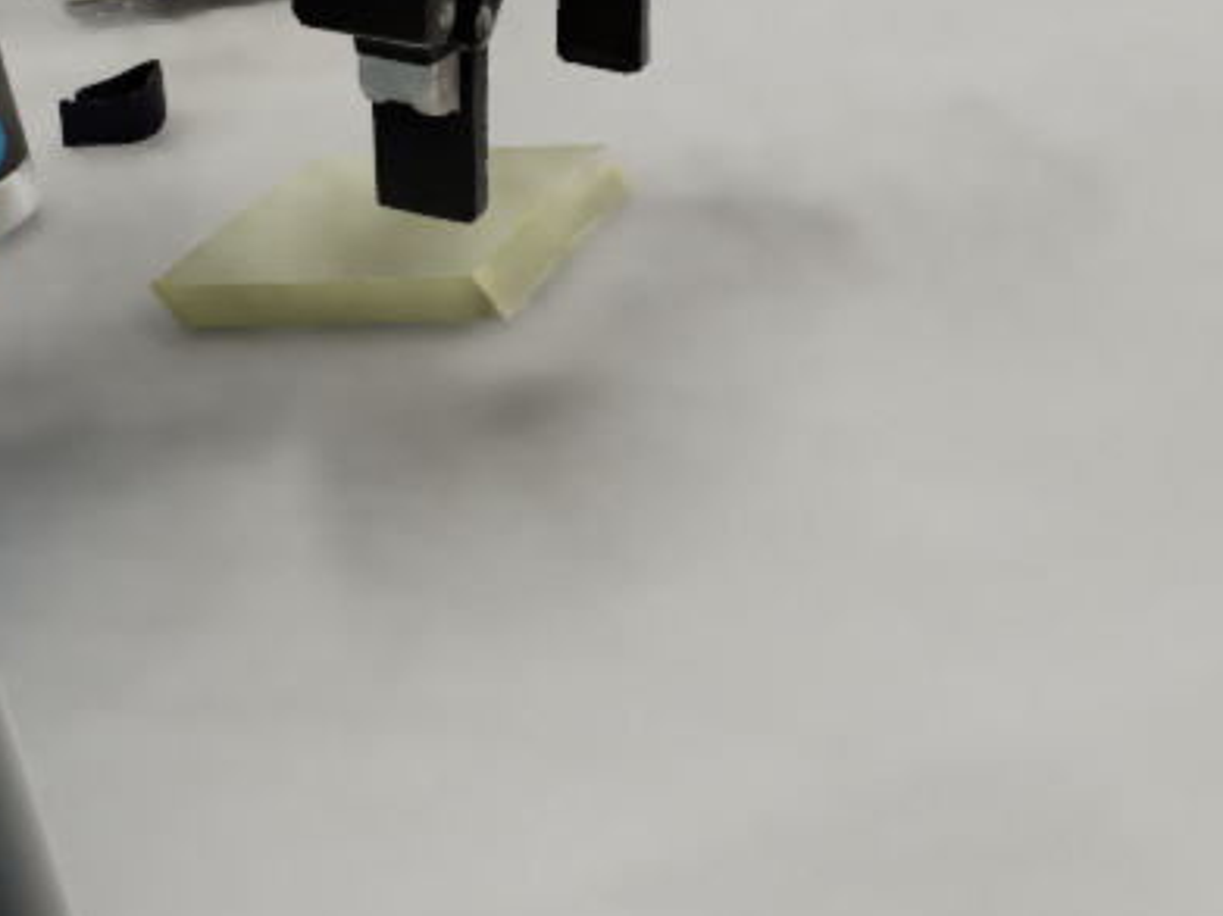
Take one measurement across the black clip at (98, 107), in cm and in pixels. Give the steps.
True size ≈ 2.9 cm
Edge pixels: (59, 113), (165, 98)
Size in the image = √((165 - 59)² + (113 - 98)²) = 107 px
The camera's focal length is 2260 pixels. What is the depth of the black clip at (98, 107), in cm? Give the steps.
Depth = focal length · true size / size in the image = 2260 · 2.9 / 107 = 61.3 cm
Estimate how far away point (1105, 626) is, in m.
0.322
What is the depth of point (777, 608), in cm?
34.1
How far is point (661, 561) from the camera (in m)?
0.360
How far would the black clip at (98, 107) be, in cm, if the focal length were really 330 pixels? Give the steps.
Depth = focal length · true size / size in the image = 330 · 2.9 / 107 = 8.9 cm
